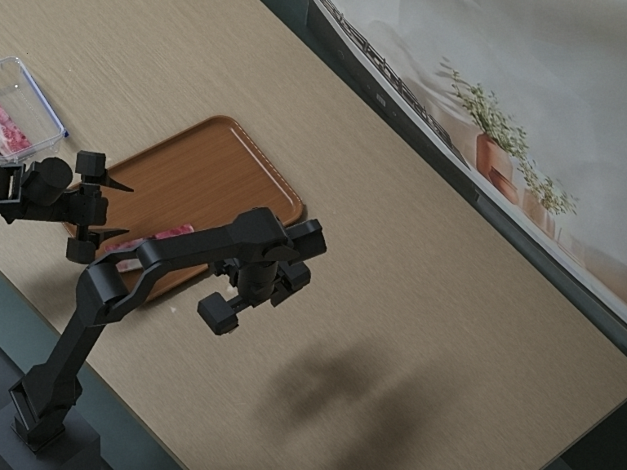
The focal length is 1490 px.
[request] Guess how far the spot at x=286, y=92 is from the lens. Use feet. Tell me briefly.
[reply] About 9.3 ft from the camera.
[request] How far into the scene is the spot at x=97, y=13, counting from the camera in feet? Tell me briefly.
[reply] Looks like 9.5 ft.
[request] Quick one: depth of the spot at x=520, y=77 in feet? Tell me briefly.
[reply] About 7.6 ft.
[request] What is the direct line distance between the spot at x=240, y=36 and the spot at x=624, y=192 in feet? Tell me briefly.
[reply] Best guess: 3.0 ft.
